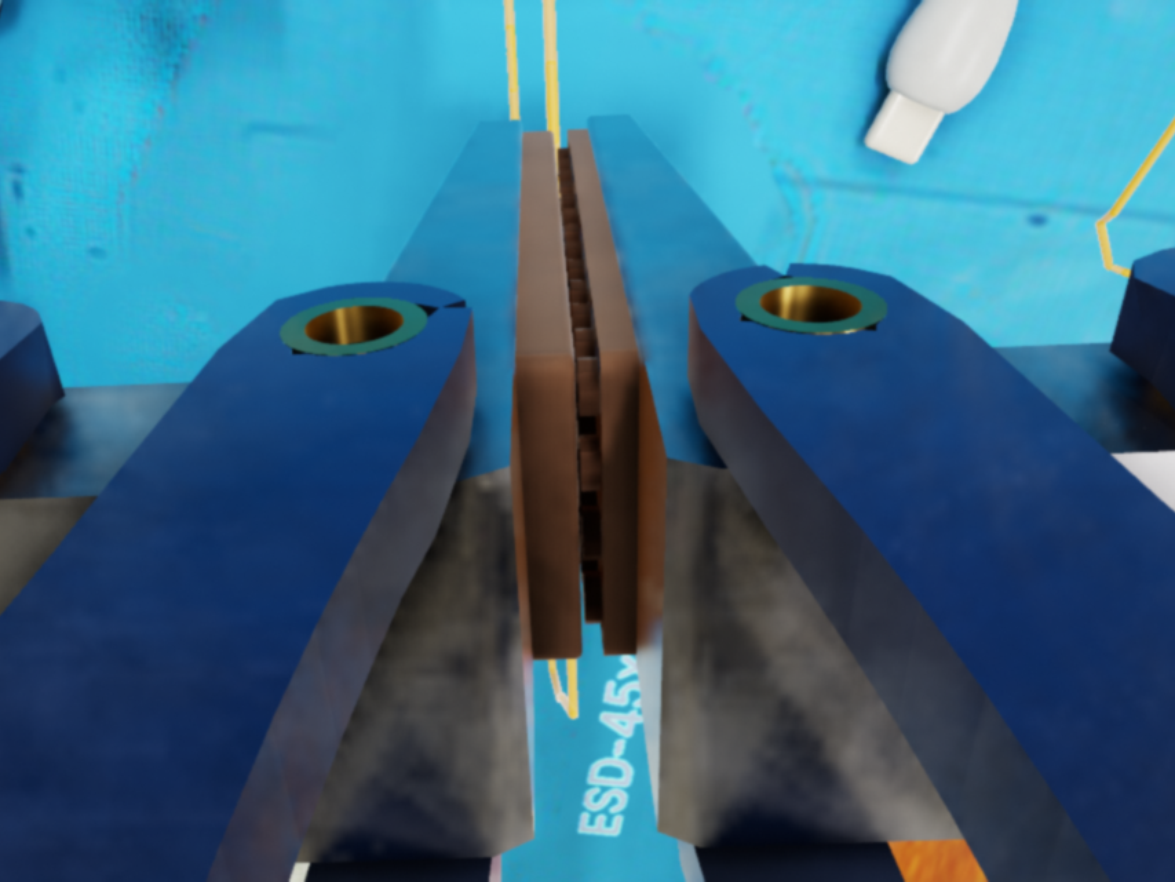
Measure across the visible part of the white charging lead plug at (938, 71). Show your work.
Physical span ~ 1.3 cm
Opposite edges: (892, 48), (979, 91)
Span in pixels = sqrt((979 - 892)**2 + (91 - 48)**2) = 97 px
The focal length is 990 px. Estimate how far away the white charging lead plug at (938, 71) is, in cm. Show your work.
Distance from the camera = focal length * physical span / span in pixels = 990 * 1.3 / 97 = 13.3 cm
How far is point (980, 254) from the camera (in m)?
0.15
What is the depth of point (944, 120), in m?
0.14
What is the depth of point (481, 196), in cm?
7.3
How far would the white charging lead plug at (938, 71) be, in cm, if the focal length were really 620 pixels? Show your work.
Distance from the camera = focal length * physical span / span in pixels = 620 * 1.3 / 97 = 8.3 cm
